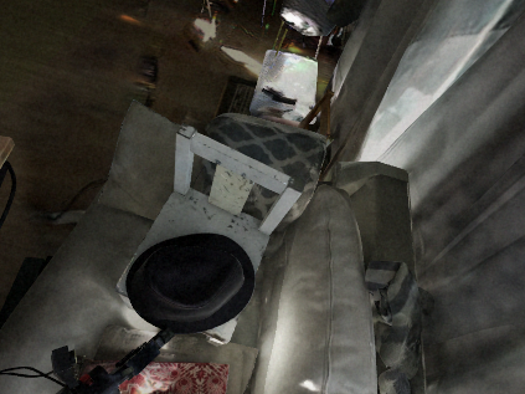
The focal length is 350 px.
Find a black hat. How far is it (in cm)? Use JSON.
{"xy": [161, 276], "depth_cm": 66.3}
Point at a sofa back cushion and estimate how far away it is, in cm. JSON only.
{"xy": [327, 367], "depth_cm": 64.9}
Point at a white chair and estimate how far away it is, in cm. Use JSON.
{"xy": [207, 214], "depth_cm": 84.2}
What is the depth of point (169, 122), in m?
1.092
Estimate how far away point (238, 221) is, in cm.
84.9
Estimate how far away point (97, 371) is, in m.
0.590
